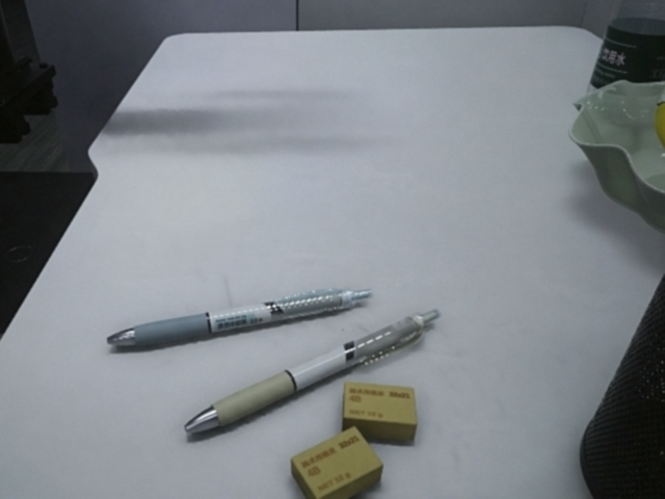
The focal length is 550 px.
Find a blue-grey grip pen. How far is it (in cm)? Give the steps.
Pixel: (283, 306)
Endpoints: (107, 340), (372, 291)
Size in pixels = √((372 - 107)² + (340 - 291)²) = 269 px
Real size ≈ 15.0 cm
Distance from the camera = focal length × real size / size in pixels = 550 × 15.0 / 269 = 30.7 cm
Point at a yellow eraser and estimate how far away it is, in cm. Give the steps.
Pixel: (381, 416)
Endpoints: (342, 407), (416, 414)
Size in pixels = √((416 - 342)² + (414 - 407)²) = 74 px
Real size ≈ 3.2 cm
Distance from the camera = focal length × real size / size in pixels = 550 × 3.2 / 74 = 23.8 cm
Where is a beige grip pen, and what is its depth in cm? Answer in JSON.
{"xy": [339, 355], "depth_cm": 27.6}
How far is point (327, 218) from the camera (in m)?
0.398
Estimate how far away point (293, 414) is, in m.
0.261
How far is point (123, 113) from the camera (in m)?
0.572
